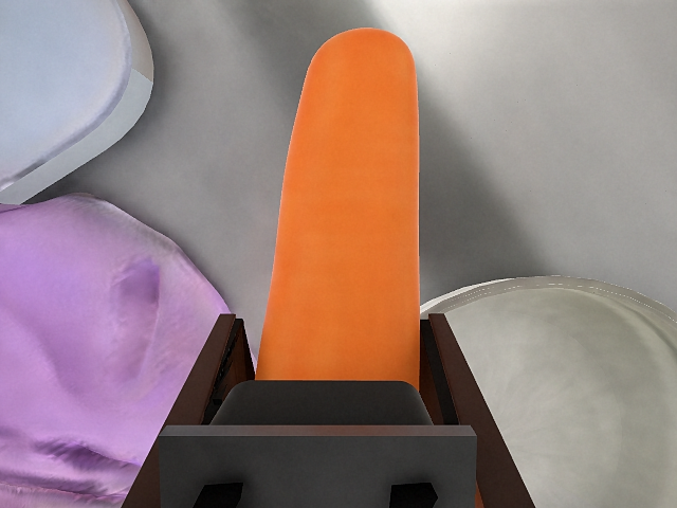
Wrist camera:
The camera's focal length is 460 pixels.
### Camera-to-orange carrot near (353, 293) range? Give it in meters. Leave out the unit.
0.11

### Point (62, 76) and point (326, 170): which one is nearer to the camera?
point (326, 170)

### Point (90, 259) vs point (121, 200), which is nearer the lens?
point (90, 259)

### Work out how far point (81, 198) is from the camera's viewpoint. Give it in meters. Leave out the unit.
0.22

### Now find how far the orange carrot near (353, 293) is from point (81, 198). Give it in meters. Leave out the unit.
0.18

